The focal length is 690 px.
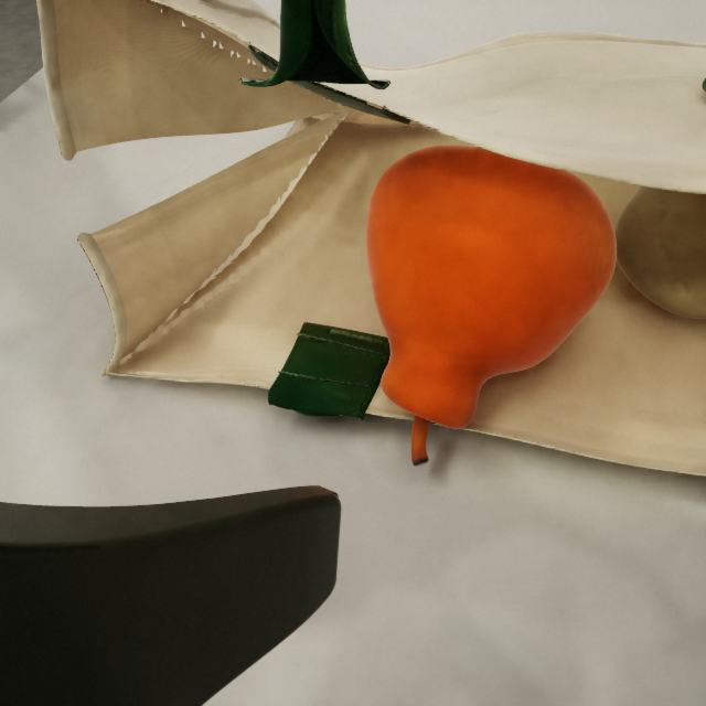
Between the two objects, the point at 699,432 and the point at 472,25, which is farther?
the point at 472,25

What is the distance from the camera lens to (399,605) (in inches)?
7.90

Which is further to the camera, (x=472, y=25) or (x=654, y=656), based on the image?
(x=472, y=25)

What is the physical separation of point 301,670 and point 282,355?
0.359ft

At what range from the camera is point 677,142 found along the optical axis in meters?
0.219

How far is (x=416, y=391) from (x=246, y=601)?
4.41 inches

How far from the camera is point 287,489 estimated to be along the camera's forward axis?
0.123 metres

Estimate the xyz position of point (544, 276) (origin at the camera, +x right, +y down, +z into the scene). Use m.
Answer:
(0.054, -0.022, 0.196)

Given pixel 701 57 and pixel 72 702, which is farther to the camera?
pixel 701 57

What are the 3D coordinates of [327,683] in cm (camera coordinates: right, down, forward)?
(-0.7, 8.9, 18.6)

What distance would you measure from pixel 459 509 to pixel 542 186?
0.337 feet

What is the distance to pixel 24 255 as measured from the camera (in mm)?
329

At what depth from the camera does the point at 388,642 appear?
193 mm

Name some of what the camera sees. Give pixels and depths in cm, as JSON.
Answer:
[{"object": "orange fruit", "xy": [474, 263], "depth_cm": 19.5}]

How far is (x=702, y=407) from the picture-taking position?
0.227m

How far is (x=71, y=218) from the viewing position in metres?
0.349

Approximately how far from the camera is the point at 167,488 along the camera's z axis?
0.232 m

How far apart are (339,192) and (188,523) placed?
25.1 cm
